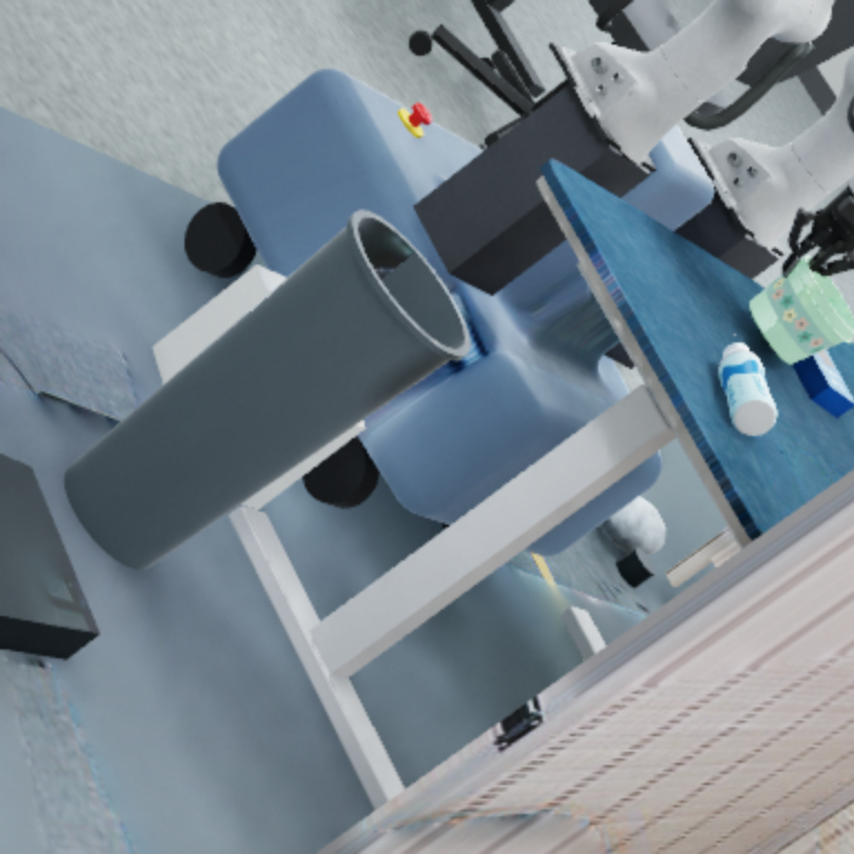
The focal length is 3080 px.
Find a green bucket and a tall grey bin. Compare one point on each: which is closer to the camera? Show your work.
Green bucket: pixel (821, 323), depth ~ 470.8 cm
Tall grey bin: pixel (267, 388), depth ~ 412.3 cm
Depths: 412.3 < 470.8
Closer: tall grey bin
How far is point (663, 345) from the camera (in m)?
4.299
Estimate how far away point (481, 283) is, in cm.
494.0
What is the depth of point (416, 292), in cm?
427.8
